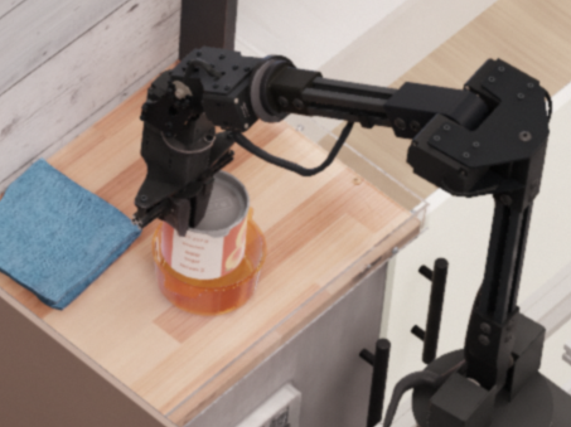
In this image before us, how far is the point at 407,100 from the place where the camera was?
3125mm

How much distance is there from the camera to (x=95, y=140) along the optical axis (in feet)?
11.719

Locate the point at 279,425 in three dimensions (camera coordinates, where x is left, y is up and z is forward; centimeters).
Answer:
(0.5, -16.7, 356.6)

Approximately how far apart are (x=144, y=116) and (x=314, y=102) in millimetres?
168

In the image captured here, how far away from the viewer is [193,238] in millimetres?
3407

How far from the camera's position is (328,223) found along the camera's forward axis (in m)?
3.531

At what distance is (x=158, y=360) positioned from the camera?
3434 millimetres

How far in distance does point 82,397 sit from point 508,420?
0.341 meters

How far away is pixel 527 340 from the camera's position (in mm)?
3295

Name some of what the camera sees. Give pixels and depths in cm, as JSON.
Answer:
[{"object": "blue folded cloth", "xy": [62, 216], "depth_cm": 350.9}]

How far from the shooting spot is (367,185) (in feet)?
11.674

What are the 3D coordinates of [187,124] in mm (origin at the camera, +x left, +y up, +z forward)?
(72, 65, 3294)

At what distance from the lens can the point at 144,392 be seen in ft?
11.199
